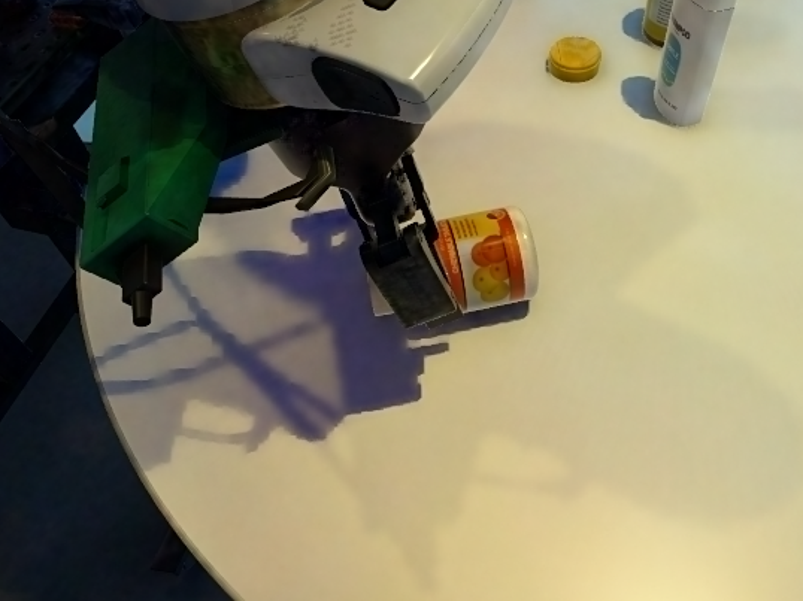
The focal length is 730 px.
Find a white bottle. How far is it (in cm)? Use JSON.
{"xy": [679, 93], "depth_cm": 51.0}
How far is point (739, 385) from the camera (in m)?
0.40
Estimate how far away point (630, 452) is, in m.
0.38
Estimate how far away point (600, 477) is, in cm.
37.2
